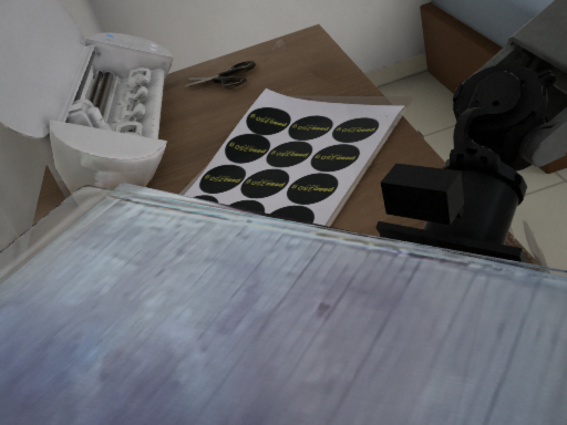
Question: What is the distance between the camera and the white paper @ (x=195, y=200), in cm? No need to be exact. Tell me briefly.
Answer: Roughly 37 cm.

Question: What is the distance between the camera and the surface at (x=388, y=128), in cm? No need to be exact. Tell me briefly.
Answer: Roughly 76 cm.

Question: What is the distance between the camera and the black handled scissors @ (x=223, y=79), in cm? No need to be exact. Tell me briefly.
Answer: Roughly 102 cm.

